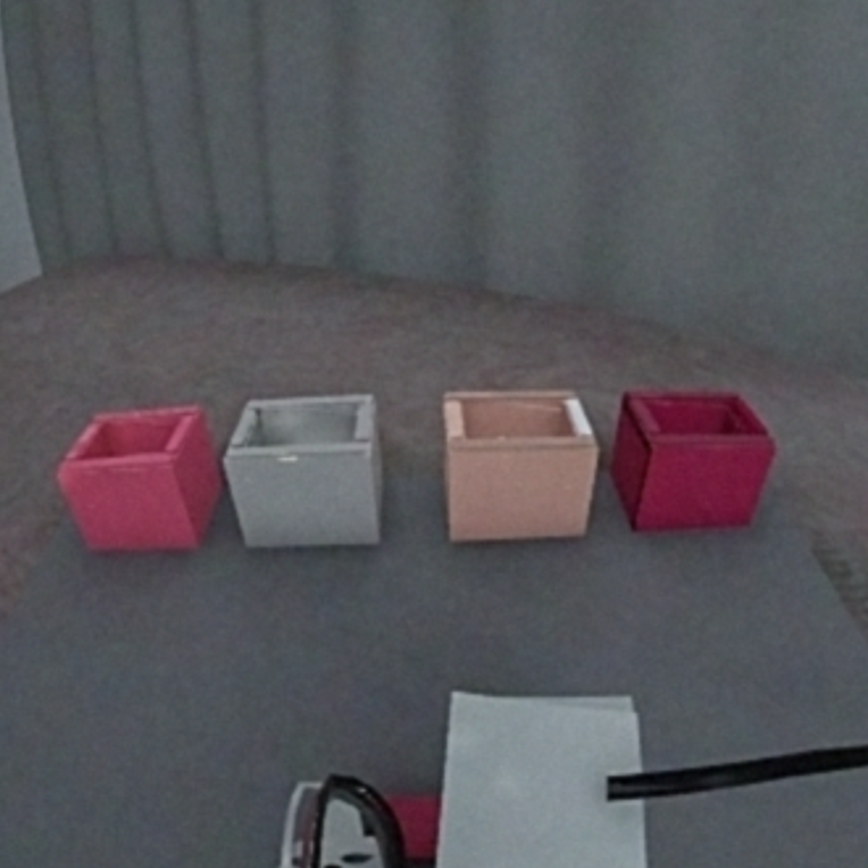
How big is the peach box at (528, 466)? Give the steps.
True size ≈ 6.3 cm
Edges: (445, 466), (597, 466)
Apparent size = 597 - 445 = 152 px
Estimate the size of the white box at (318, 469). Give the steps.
True size ≈ 6.6 cm
Edges: (226, 473), (380, 468)
Apparent size = sqrt((380 - 226)^2 + (473 - 468)^2) = 154 px
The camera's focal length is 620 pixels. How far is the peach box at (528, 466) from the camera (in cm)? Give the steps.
Distance from the camera = focal length * true size / apparent size = 620 * 6.3 / 152 = 25.7 cm
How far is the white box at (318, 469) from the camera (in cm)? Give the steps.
Distance from the camera = focal length * true size / apparent size = 620 * 6.6 / 154 = 26.6 cm
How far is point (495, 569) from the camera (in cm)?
26.0
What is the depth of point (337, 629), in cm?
23.3
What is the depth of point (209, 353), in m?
0.45
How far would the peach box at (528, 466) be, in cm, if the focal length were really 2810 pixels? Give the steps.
Distance from the camera = focal length * true size / apparent size = 2810 * 6.3 / 152 = 116.5 cm
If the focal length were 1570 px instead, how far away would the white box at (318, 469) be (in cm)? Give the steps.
Distance from the camera = focal length * true size / apparent size = 1570 * 6.6 / 154 = 67.3 cm
